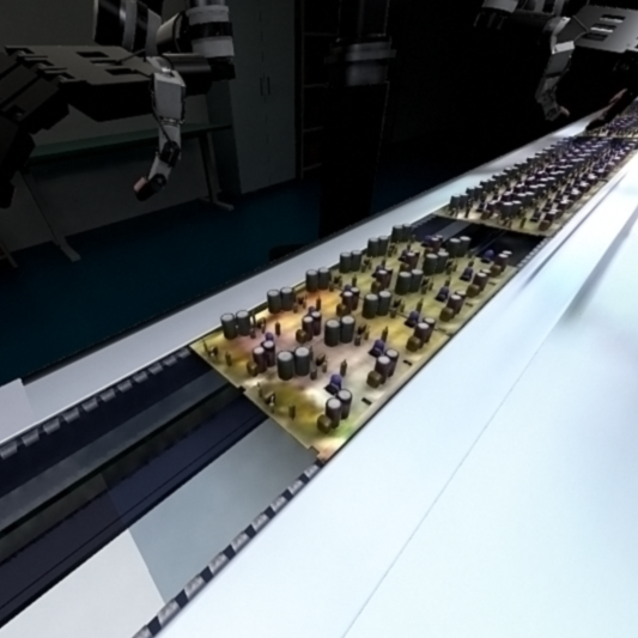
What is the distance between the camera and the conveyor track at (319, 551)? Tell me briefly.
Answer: 12.5cm, roughly.
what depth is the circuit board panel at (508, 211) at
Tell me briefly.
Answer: The camera is 47.5cm from the circuit board panel at (508, 211).
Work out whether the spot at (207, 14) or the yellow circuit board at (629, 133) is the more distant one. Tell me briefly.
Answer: I'd go with the yellow circuit board at (629, 133).
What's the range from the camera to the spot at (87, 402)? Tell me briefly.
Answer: It's 18.3cm away.
